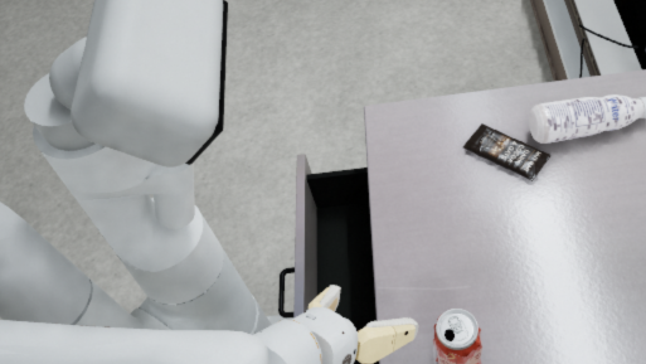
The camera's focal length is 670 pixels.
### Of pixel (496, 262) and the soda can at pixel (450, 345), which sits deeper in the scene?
Pixel (496, 262).

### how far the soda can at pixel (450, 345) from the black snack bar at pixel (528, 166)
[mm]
Approximately 381 mm.

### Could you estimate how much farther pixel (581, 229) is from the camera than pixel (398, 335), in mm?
Approximately 178 mm.

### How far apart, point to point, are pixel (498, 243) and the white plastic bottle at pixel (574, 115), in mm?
Approximately 246 mm.

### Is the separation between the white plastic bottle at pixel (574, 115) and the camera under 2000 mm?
Yes.

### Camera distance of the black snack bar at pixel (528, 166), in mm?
Approximately 1072 mm.

